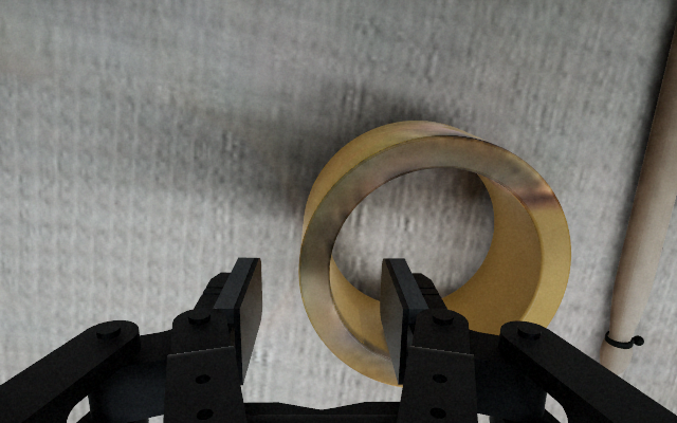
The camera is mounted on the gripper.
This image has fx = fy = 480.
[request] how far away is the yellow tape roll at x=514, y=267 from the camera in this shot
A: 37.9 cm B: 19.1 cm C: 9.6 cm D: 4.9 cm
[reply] B: 19.1 cm
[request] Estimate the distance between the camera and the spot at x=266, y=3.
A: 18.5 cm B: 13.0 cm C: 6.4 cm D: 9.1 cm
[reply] A: 18.5 cm
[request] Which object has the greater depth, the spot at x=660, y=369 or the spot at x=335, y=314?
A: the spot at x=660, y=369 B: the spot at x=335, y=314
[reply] A: the spot at x=660, y=369
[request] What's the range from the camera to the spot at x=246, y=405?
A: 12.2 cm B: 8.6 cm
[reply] B: 8.6 cm
